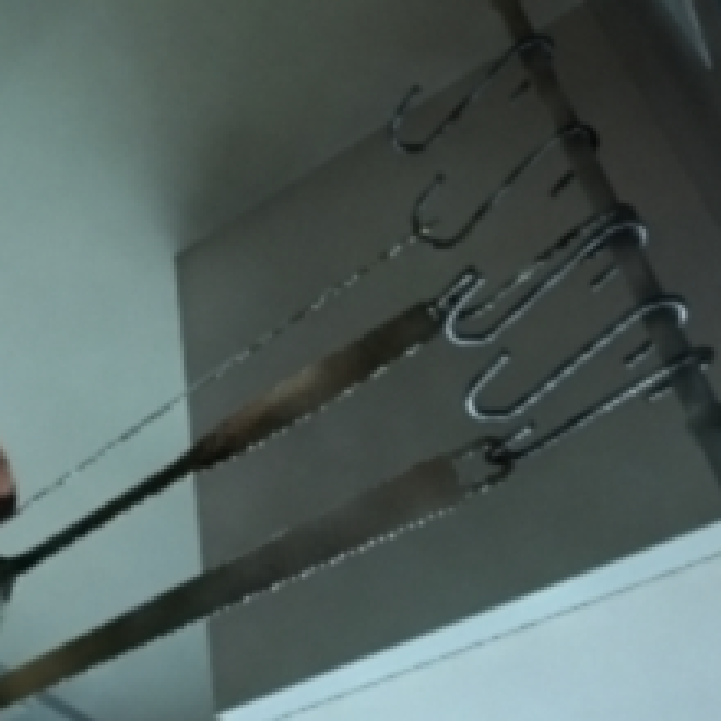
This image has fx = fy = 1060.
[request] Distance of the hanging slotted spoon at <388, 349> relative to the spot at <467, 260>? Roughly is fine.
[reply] About 14 centimeters.
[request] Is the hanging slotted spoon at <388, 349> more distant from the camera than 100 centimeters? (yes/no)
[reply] No.
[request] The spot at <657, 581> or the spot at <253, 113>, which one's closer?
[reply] The spot at <657, 581>.
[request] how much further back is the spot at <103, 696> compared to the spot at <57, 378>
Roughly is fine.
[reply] About 28 centimeters.
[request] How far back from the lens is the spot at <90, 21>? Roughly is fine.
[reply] About 57 centimeters.
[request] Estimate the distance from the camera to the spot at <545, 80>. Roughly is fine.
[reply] About 47 centimeters.
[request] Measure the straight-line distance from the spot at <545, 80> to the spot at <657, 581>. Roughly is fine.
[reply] About 20 centimeters.
